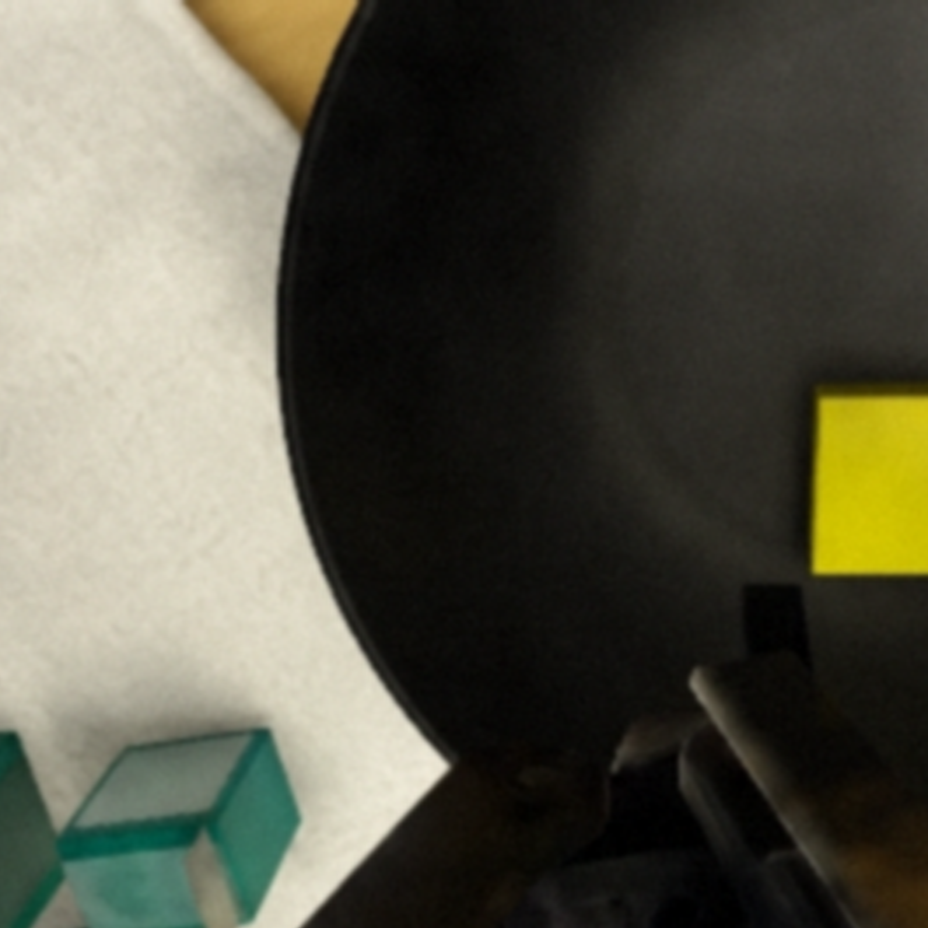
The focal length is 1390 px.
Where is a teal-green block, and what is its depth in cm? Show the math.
Position in the image: (169, 866)
Opposite edges: (60, 860), (296, 827)
Span in the image = sqrt((296 - 60)^2 + (860 - 827)^2) = 238 px
Actual span: about 4.4 cm
Depth = focal length * actual span / span in the image = 1390 * 4.4 / 238 = 25.7 cm
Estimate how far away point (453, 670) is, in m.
0.209
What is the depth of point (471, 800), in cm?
11.6
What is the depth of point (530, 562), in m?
0.233
